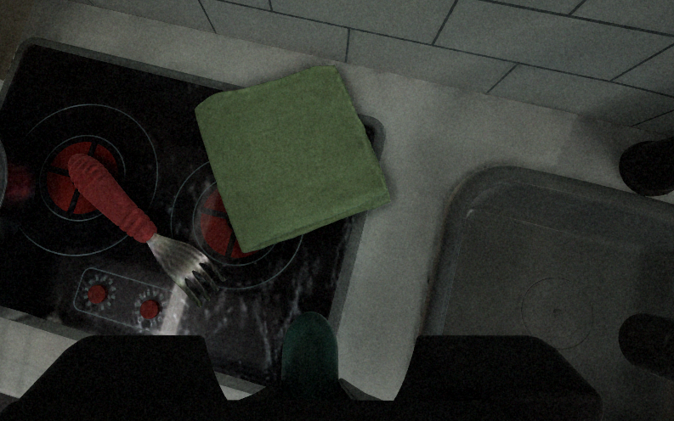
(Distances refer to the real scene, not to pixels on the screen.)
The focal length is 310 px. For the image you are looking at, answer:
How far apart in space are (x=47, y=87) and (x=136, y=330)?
18.5 cm

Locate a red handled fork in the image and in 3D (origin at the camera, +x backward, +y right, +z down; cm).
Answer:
[117,210], at (-18.4, -13.9, 0.0)

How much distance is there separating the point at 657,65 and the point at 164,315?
0.309 meters

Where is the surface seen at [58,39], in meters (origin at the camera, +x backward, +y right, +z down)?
(-0.214, -0.211, -0.129)

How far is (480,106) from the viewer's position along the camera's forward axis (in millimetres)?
226

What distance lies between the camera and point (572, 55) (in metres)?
0.178

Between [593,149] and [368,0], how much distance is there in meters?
0.181

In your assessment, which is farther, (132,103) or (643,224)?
(643,224)

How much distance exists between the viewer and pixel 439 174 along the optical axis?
219 mm

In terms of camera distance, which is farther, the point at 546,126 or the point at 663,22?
the point at 546,126

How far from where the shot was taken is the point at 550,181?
217 mm

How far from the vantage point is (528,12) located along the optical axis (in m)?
0.156

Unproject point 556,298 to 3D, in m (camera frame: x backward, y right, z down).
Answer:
(-0.279, 0.180, 0.073)

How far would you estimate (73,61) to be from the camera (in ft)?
0.684

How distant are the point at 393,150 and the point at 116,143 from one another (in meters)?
0.193

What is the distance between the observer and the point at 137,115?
0.207 metres

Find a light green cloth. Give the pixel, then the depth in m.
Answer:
(275,154), 0.204 m

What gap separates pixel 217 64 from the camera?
219mm

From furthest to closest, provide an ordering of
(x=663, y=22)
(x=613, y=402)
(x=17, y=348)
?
(x=613, y=402) → (x=17, y=348) → (x=663, y=22)
